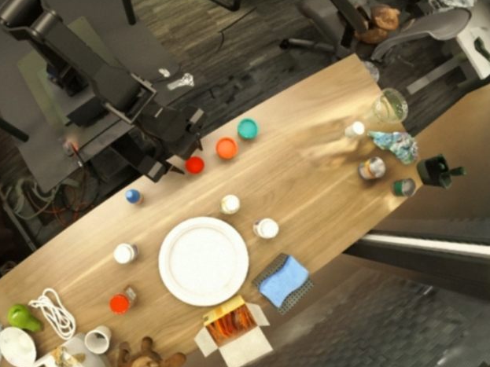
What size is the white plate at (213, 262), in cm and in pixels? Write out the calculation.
Actual span ≈ 21.9 cm
Edges: (203, 216), (203, 305)
Span in the image = 305 - 216 = 89 px
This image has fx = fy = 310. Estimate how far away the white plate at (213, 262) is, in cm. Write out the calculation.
Depth = focal length * actual span / span in the image = 310 * 21.9 / 89 = 76.3 cm
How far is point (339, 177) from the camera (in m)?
0.79
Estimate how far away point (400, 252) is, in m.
0.62
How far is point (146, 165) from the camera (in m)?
0.64
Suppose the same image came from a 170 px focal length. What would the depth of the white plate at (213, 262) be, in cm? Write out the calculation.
Depth = focal length * actual span / span in the image = 170 * 21.9 / 89 = 41.8 cm
